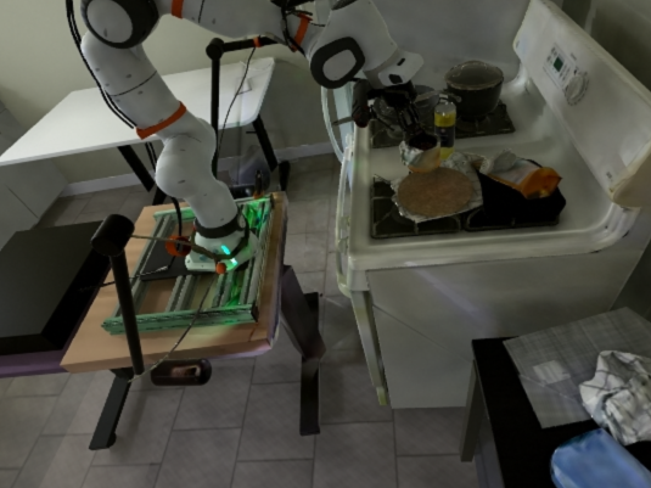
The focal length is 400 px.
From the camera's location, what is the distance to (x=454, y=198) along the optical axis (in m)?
0.923

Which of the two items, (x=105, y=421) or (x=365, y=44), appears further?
(x=105, y=421)

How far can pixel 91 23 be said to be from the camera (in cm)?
70.0

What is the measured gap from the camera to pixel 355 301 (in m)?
1.032

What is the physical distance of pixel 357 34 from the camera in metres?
0.780

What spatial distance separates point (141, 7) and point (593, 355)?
108.4 cm

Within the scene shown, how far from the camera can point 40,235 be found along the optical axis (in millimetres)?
1499

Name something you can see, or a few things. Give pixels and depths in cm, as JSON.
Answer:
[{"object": "checked towel", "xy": [635, 399], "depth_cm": 68.2}, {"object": "place mat", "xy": [572, 360], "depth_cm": 79.3}]

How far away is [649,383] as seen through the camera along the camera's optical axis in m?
0.695

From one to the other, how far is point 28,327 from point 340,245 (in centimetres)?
92.0

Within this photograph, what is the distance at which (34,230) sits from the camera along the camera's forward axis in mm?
1528

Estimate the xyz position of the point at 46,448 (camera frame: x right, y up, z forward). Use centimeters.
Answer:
(-117.5, -86.9, 175.4)

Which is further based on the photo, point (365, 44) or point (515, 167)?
point (515, 167)

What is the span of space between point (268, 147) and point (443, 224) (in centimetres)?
192.7

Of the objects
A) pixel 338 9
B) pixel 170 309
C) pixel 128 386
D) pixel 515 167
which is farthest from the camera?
pixel 128 386

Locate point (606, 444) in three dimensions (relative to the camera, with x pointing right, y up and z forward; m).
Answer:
(0.496, -0.353, 0.657)

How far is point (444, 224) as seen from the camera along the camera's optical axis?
0.962m

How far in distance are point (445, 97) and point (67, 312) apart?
1364 millimetres
